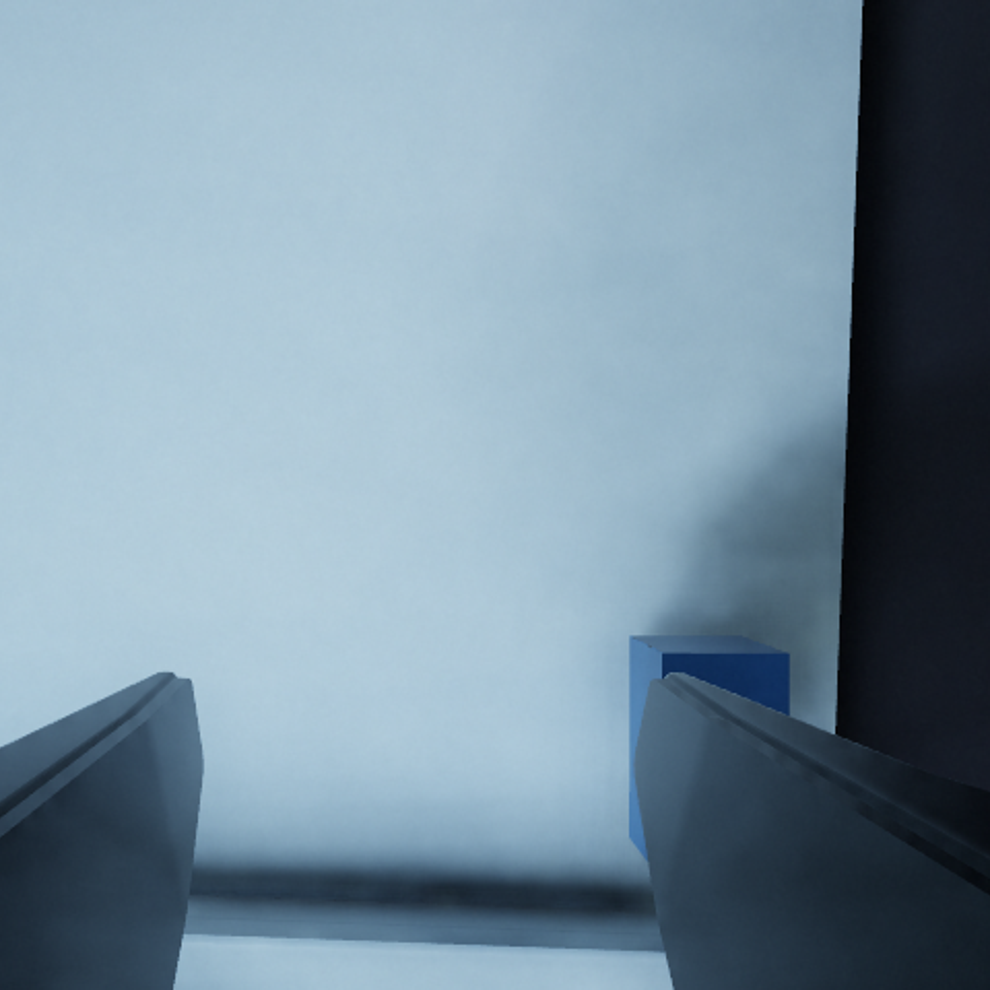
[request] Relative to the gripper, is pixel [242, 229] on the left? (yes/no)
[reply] Yes
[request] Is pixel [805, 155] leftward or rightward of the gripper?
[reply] Right
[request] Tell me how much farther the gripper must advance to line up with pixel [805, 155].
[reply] Roughly 70 mm
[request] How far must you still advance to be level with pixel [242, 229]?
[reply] Roughly 64 mm
